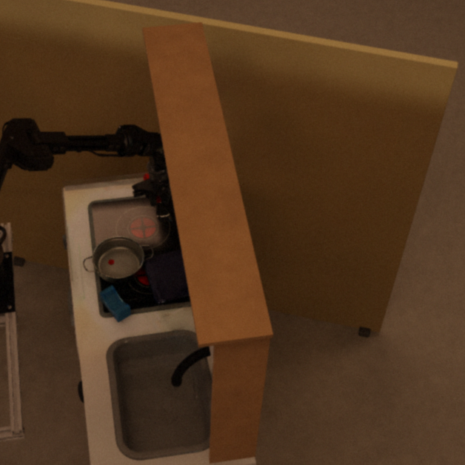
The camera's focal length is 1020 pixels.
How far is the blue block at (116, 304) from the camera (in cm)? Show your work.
True size ≈ 6.8 cm
Edges: (104, 289), (126, 317)
Size in pixels = √((126 − 104)² + (317 − 289)²) = 36 px
Depth = focal length × true size / size in pixels = 1020 × 6.8 / 36 = 192.7 cm
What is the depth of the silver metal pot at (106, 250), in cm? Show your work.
True size ≈ 9.9 cm
Edges: (102, 278), (133, 239)
Size in pixels = √((133 − 102)² + (278 − 239)²) = 50 px
Depth = focal length × true size / size in pixels = 1020 × 9.9 / 50 = 202.0 cm
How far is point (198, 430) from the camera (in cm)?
186.5
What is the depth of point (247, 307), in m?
1.443
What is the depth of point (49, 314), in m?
2.722
